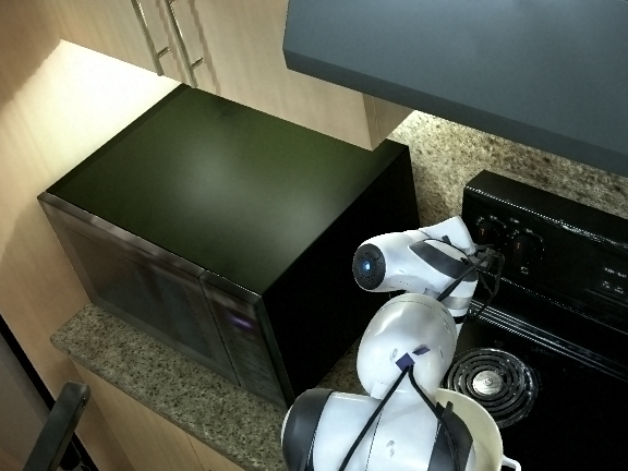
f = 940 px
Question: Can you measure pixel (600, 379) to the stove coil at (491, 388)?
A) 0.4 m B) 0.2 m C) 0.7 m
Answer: B

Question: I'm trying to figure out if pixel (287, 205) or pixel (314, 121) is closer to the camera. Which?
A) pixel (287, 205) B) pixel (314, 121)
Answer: B

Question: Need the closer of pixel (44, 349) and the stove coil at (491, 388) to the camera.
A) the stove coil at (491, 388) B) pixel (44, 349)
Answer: A

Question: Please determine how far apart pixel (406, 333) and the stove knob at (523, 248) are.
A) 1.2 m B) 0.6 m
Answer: B

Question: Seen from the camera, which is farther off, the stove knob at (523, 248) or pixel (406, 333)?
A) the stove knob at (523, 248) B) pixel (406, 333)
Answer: A

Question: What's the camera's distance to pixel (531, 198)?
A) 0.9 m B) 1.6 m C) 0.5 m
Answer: B

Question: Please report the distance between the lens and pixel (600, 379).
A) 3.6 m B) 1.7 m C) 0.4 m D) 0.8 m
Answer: B

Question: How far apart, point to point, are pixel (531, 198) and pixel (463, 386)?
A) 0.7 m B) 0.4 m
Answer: B

